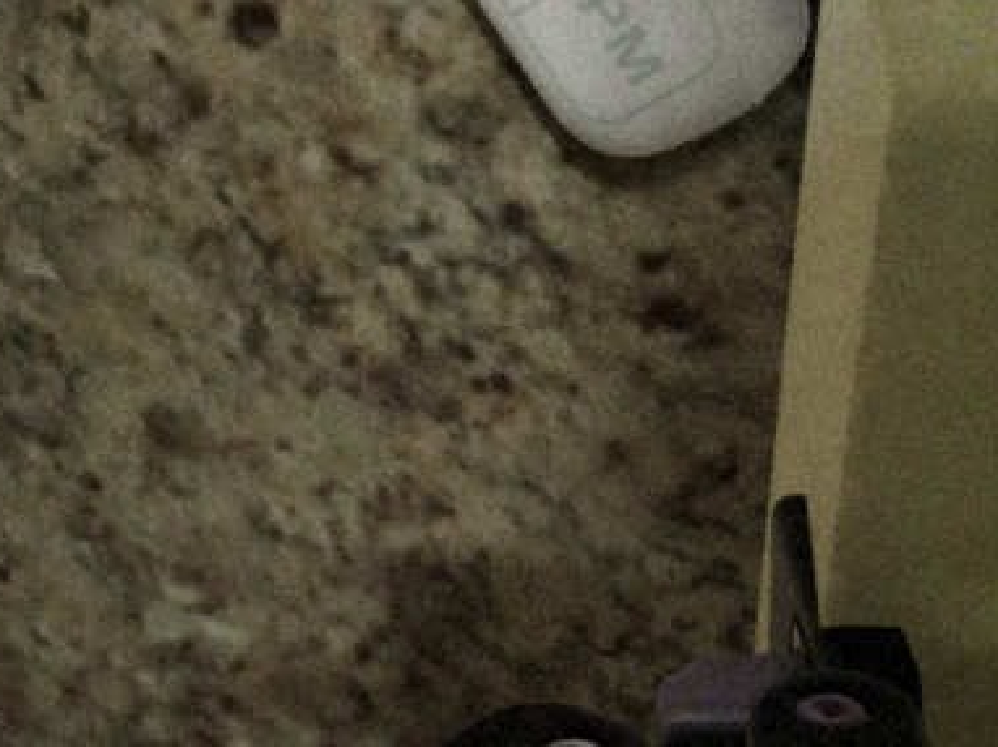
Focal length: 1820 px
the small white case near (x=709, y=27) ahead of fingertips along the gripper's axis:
98 mm
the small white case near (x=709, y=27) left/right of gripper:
left
